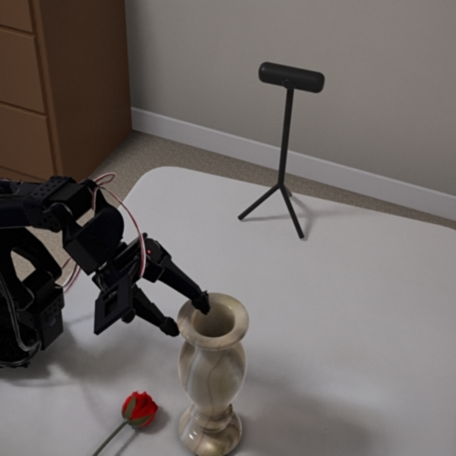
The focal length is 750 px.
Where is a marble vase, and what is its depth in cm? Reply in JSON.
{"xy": [209, 409], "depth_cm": 81.2}
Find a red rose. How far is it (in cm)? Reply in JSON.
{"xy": [136, 413], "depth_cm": 86.6}
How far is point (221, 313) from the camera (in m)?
0.778
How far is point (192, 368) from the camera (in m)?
0.769
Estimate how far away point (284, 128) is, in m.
1.060
